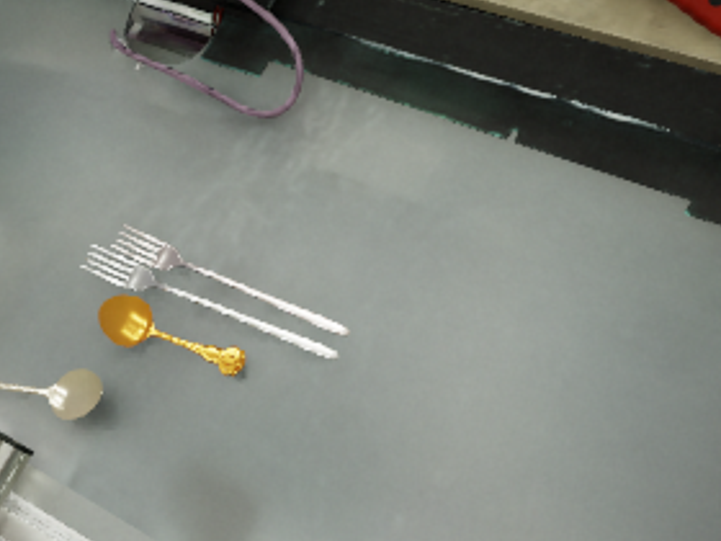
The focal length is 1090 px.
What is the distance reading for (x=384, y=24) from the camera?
38.42 inches

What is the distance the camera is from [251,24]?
3.294 feet

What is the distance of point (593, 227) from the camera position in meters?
0.861

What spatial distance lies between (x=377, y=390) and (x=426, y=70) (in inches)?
11.26

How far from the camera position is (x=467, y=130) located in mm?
916

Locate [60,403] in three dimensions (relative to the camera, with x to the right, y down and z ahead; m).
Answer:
(-0.250, 0.111, 0.886)

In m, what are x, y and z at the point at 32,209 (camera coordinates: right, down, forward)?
(-0.303, -0.055, 0.975)

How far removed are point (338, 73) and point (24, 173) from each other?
1.016ft

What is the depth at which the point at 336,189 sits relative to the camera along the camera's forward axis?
3.015ft

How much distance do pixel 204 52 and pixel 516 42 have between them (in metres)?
0.284

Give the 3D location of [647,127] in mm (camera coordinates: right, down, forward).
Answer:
(223, -113, 884)

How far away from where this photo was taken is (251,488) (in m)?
0.834

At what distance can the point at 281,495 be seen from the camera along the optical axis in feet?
2.713

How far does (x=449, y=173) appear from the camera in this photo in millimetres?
903

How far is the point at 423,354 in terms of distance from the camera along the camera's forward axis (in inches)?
33.39

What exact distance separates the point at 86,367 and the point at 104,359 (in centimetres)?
1.7

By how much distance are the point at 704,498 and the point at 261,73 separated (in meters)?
0.505
